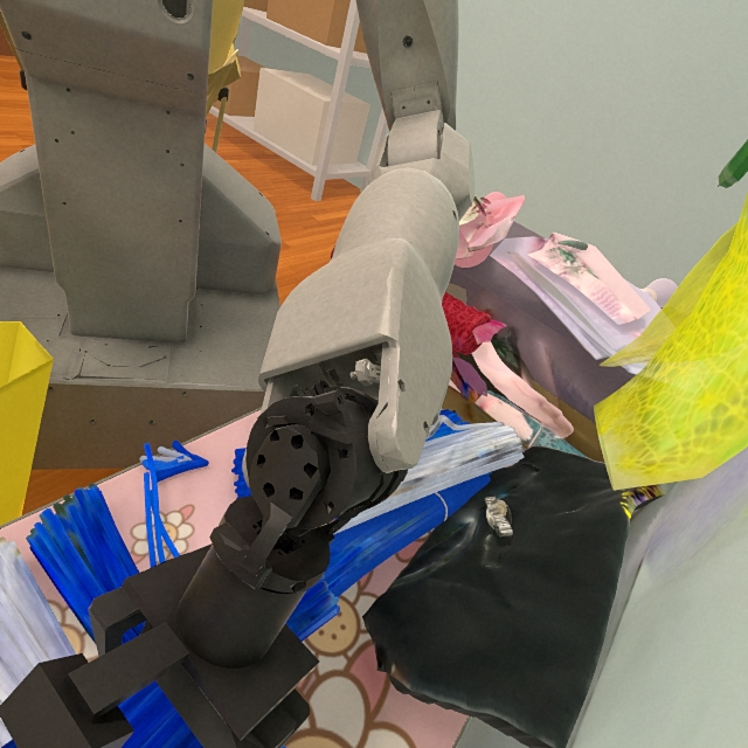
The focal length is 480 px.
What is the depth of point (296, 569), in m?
0.244
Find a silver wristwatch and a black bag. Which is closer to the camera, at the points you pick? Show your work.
Silver wristwatch: at (498, 517), depth ≈ 49.0 cm
Black bag: at (489, 662), depth ≈ 35.3 cm
Compare the depths: 35.3 < 49.0
Answer: black bag
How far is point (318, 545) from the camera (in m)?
0.271
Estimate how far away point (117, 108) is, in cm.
55.7
